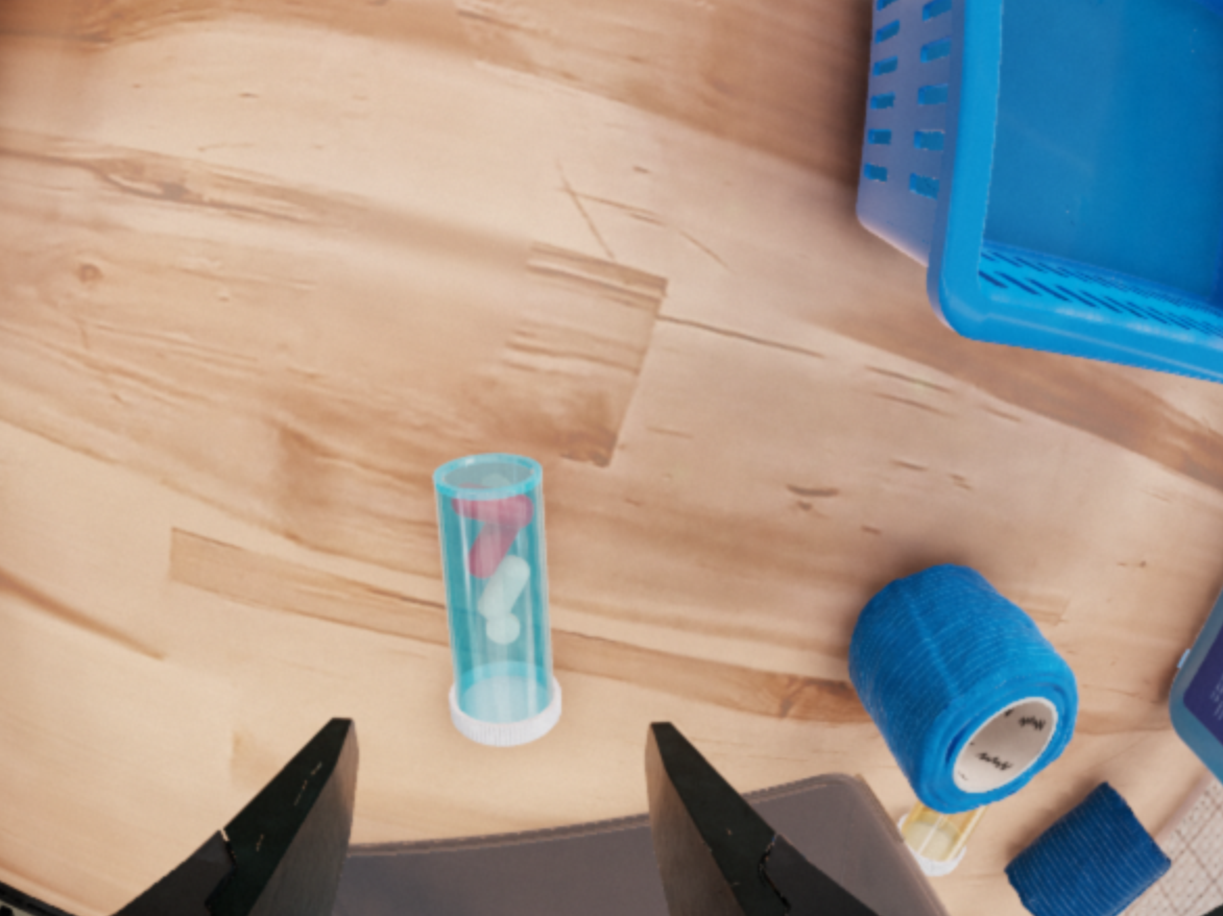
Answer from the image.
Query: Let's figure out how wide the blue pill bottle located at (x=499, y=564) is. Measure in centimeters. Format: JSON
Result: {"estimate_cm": 2.2}
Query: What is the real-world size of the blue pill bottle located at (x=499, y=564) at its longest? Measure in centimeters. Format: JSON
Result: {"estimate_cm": 6.0}
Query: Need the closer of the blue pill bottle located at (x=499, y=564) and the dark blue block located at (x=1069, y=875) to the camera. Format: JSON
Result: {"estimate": "blue pill bottle"}
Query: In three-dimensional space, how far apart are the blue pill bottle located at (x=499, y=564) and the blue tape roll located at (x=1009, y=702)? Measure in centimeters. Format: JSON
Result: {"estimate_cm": 11.5}
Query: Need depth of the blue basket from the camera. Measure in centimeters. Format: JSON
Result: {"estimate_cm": 13.7}
